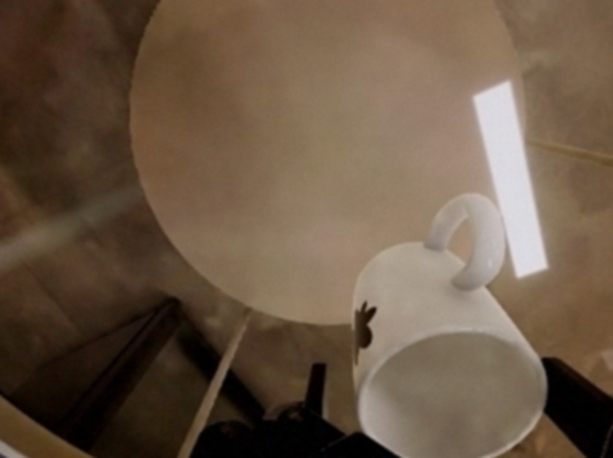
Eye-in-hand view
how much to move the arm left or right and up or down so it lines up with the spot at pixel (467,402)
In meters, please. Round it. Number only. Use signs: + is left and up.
(-0.02, -0.02)
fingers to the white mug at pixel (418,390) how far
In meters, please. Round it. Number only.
0.03
